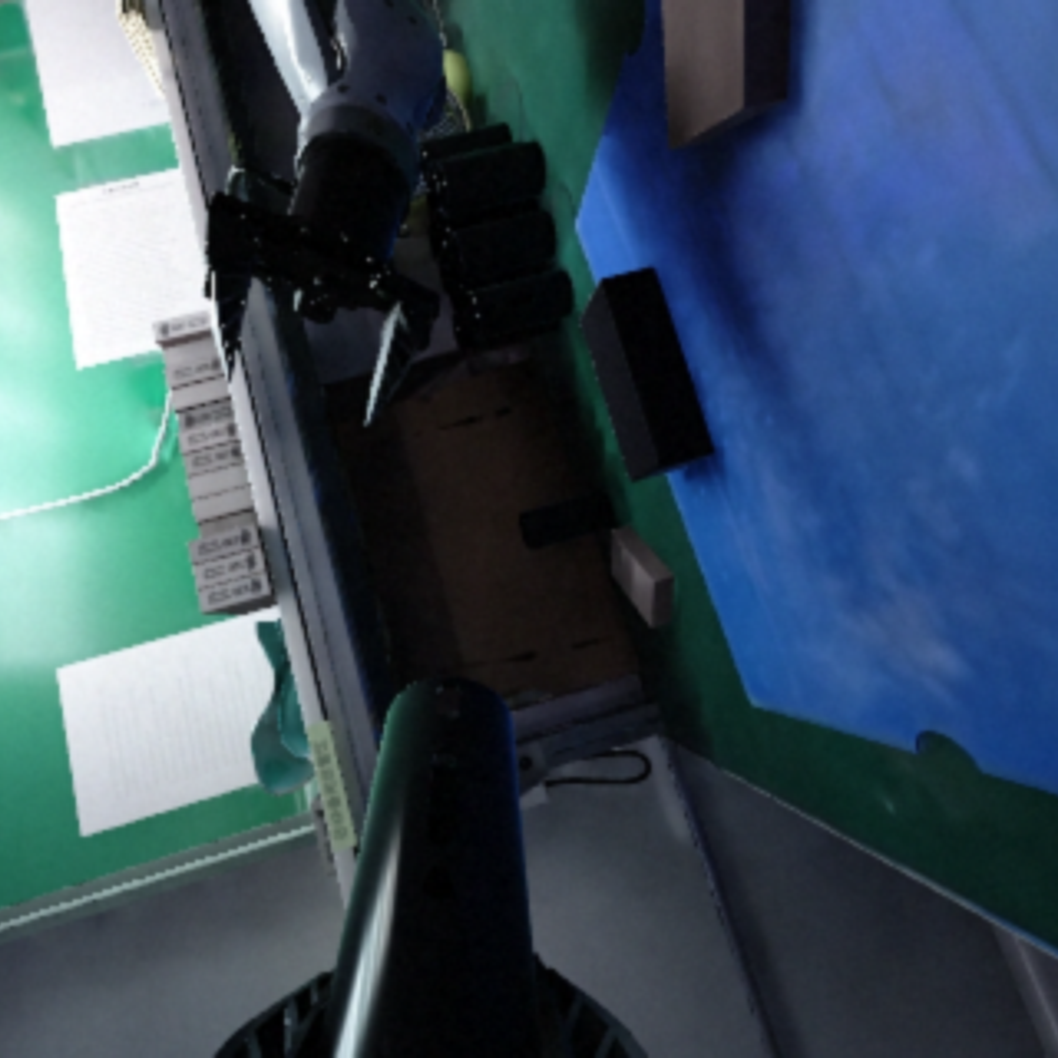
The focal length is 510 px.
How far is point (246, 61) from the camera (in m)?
0.905
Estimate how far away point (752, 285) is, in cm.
30.4
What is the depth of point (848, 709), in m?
0.324
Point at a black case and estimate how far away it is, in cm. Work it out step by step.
Location: (636, 319)
Opposite edges: (611, 274), (674, 472)
Apparent span = sqrt((674 - 611)**2 + (472 - 274)**2) = 208 px
Real span ~ 16.1 cm
Distance = focal length * real span / apparent span = 510 * 16.1 / 208 = 39.5 cm
